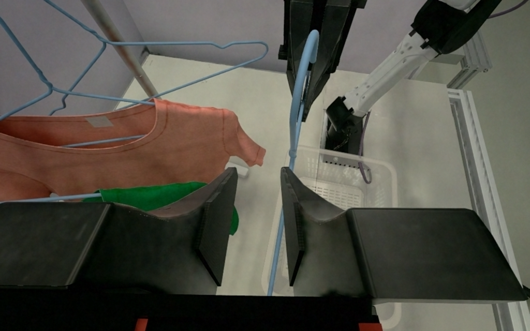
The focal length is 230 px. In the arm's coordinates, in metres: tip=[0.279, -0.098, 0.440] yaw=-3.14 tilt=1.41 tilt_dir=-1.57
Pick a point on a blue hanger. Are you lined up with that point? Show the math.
Blue hanger: at (75, 196)
Where the gripper would land if lowered vertically: (264, 247)
Offset right in the picture ~ -0.200 m
Offset up in the picture ~ 0.010 m
Picture right, in the arm's axes = (cos(yaw), sin(yaw)) = (cos(-3.14), sin(-3.14)) = (-1.000, -0.002)
Picture up, in the arm's axes = (-sin(yaw), cos(yaw)) = (0.002, -1.000)
Move = offset right * picture right + offset up * picture up = -0.200 * (-1.000, -0.002) + 0.010 * (0.002, -1.000) = (0.200, -0.010) m
New position = tip + move = (0.279, -0.098) + (0.200, -0.010) = (0.479, -0.108) m
Length of the move = sqrt(0.200**2 + (-0.010)**2) = 0.200 m
Lined up (within 0.02 m)? 0.200 >= 0.02, so no
